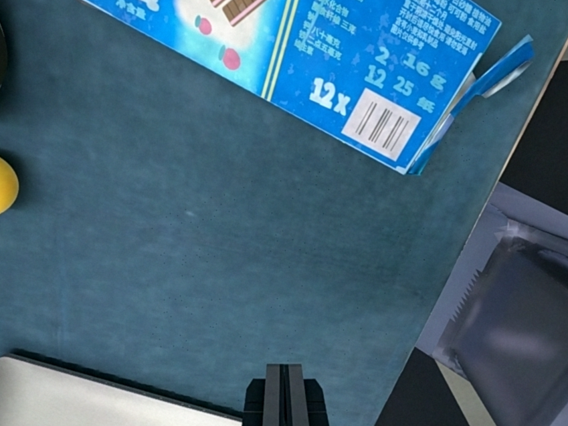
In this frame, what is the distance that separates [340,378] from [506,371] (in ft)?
0.697

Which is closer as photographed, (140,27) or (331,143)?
(140,27)

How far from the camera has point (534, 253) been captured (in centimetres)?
41.0

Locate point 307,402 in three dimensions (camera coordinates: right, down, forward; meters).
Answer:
(0.008, 0.066, 0.116)

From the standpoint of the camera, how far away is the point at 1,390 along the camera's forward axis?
33.0cm

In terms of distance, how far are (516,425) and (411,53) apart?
1.350 ft

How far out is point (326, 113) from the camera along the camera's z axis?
7.90 inches

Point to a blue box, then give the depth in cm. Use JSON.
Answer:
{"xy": [402, 46], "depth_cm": 18.7}

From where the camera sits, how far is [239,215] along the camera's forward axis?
27.4cm

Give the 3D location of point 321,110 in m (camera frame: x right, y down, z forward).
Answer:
(0.022, -0.060, 0.200)

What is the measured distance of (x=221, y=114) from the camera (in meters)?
0.244

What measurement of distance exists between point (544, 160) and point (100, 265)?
0.452 meters

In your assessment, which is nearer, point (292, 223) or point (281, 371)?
point (281, 371)

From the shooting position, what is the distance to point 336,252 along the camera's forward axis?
286 mm

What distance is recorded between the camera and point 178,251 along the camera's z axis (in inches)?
11.27

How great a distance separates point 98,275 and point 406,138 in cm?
27.4

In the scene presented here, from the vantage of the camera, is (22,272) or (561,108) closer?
(22,272)

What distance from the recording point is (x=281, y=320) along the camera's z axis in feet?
1.027
